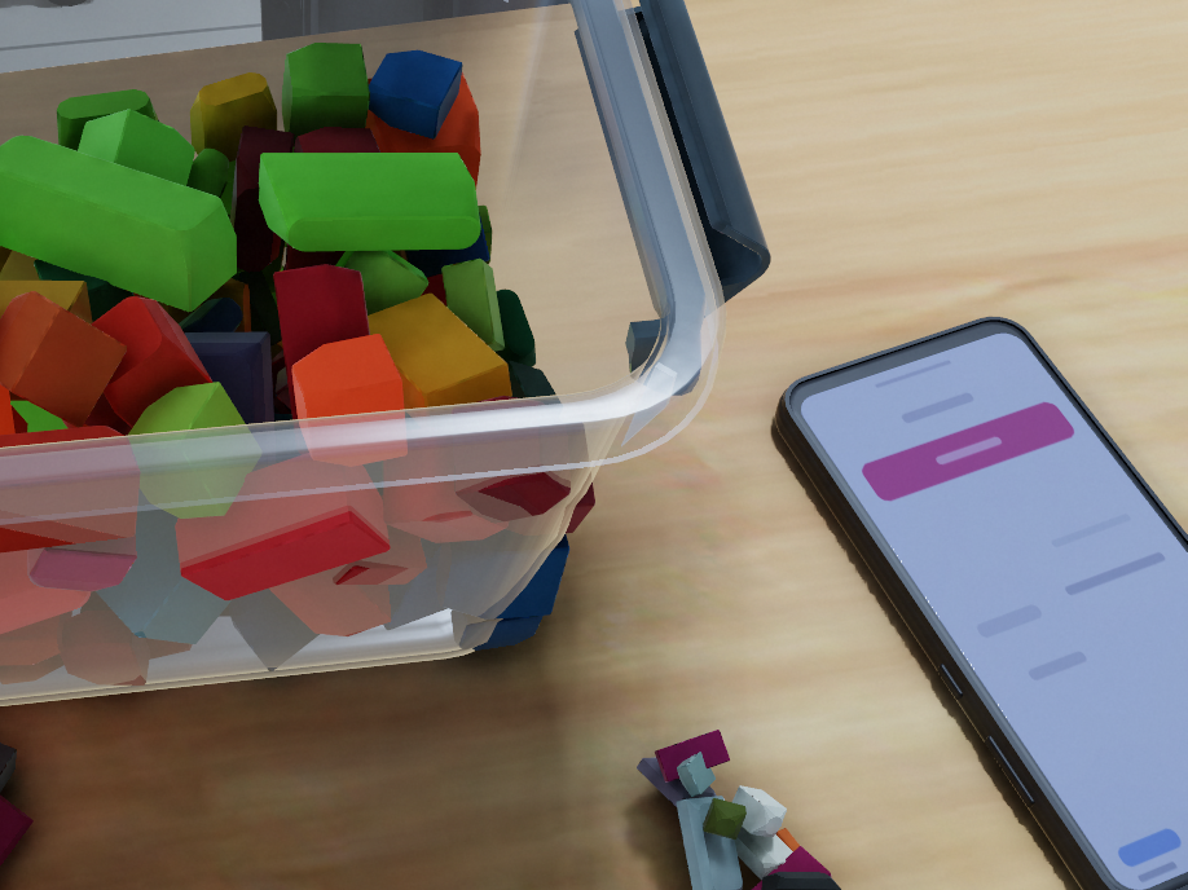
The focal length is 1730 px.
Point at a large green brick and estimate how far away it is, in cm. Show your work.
Location: (20, 186)
Edges: (89, 275), (125, 167)
Span in pixels = √((125 - 89)² + (275 - 167)²) = 114 px
Physical span ≈ 2.6 cm
Distance = focal length · physical span / span in pixels = 1730 · 2.6 / 114 = 39.5 cm
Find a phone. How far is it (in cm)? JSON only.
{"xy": [942, 465], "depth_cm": 46.6}
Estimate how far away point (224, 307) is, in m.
0.410
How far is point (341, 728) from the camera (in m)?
0.433
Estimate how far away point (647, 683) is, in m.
0.441
